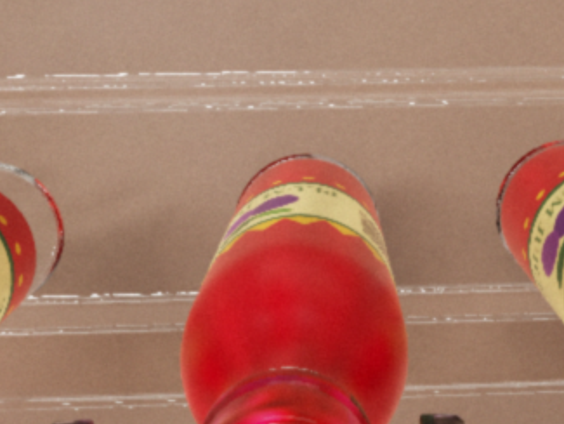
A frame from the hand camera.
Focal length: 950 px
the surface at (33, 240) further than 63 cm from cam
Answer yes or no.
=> No
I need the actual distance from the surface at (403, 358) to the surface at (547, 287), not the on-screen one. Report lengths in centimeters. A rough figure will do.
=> Close to 7 cm.
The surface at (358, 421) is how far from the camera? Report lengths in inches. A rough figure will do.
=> It's about 6 in away.
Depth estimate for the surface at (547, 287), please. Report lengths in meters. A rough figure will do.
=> 0.25 m, roughly.
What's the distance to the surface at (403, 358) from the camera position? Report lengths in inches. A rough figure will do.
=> The depth is 8 in.
